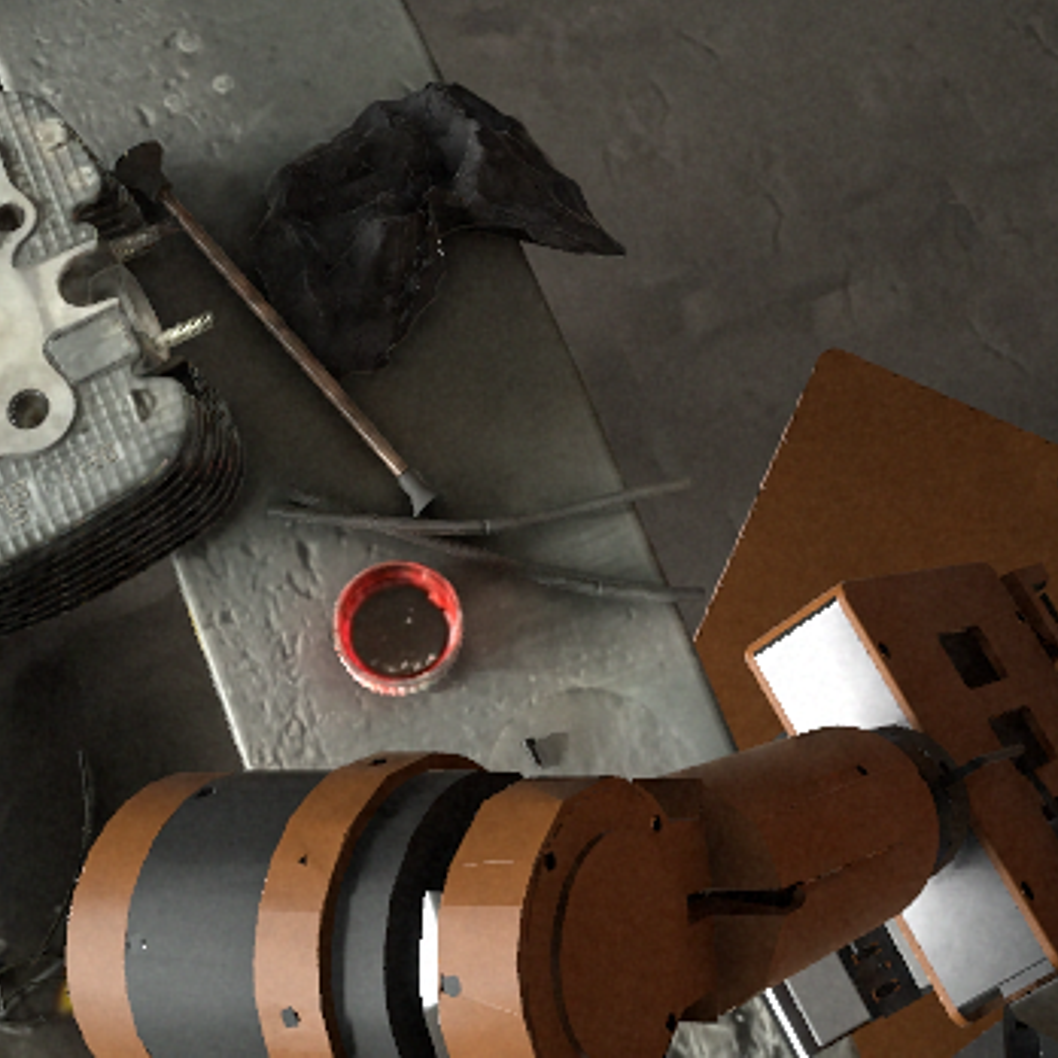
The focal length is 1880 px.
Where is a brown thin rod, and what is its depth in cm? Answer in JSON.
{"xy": [129, 171], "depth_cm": 75.0}
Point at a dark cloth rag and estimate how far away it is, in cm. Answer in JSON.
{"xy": [454, 159], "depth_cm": 77.5}
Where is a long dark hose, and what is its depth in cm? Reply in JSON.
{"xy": [366, 524], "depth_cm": 72.2}
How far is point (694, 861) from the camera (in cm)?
38.0
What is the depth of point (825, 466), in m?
1.09
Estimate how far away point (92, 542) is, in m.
0.67
